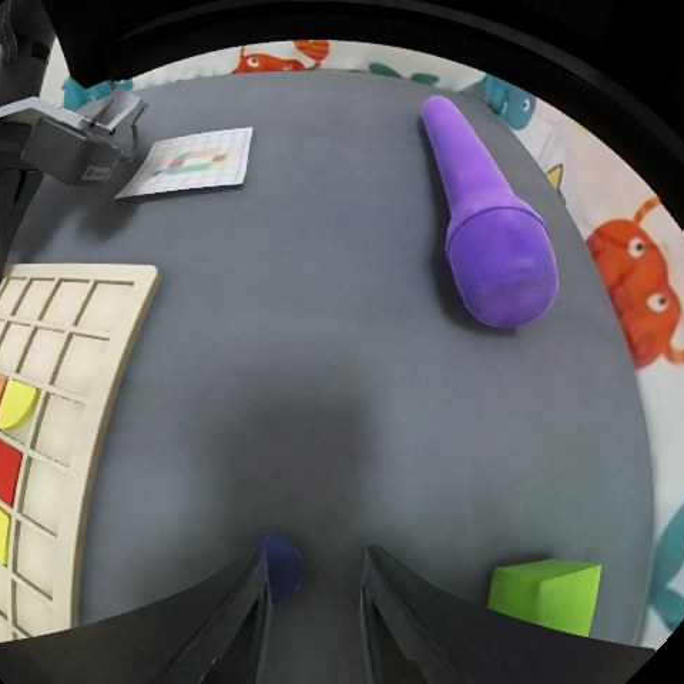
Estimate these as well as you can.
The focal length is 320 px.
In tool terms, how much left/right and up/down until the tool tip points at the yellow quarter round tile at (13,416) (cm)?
Left 13.4 cm / up 3.1 cm

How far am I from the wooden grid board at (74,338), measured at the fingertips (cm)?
Around 13.5 cm

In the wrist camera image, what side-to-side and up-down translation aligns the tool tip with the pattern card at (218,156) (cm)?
Left 6.5 cm / up 18.7 cm

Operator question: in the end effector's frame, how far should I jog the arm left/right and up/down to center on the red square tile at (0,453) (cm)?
Left 13.9 cm / up 1.5 cm

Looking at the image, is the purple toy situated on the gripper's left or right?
Right

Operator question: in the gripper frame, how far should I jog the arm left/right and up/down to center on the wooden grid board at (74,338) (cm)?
Left 11.1 cm / up 6.5 cm

